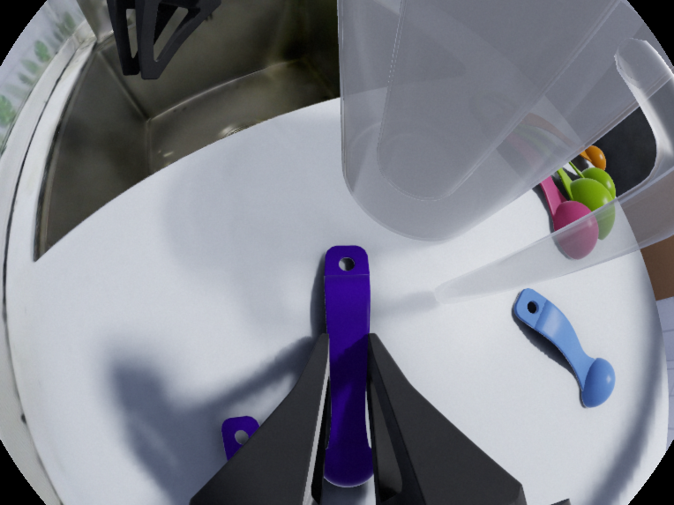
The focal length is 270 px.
- What's the depth of pixel 383,300 in this frame, in centimeters?
- roughly 11.1 centimeters
- Along the viewing direction, how far away is the blue measuring spoon located at 591,373, in centimeters?
- roughly 9.4 centimeters
- How much deeper does pixel 108,196 sit in the image than pixel 519,301, in centimeters?
- roughly 12.3 centimeters
- Range to the purple measuring spoon located at 351,331, in centimeters?
- roughly 9.6 centimeters
